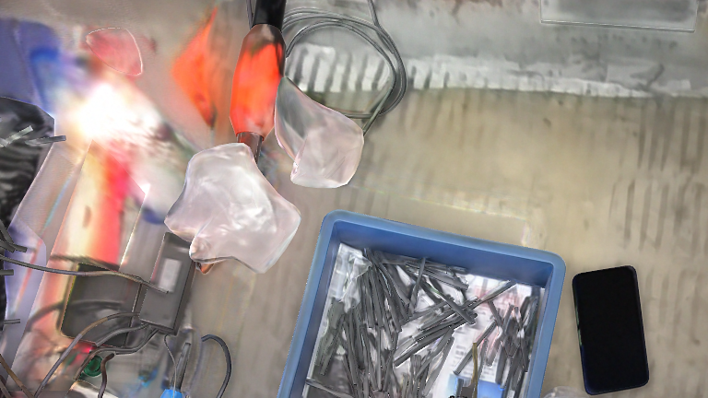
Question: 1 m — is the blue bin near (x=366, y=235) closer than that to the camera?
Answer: no

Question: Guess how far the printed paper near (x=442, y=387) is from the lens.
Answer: 1.80 m

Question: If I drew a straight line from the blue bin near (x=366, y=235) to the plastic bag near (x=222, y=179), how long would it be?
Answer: 0.19 m

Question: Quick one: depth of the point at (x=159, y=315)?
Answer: 1.82 m

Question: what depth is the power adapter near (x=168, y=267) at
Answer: 1.84 m

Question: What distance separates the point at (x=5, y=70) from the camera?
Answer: 1.98 m

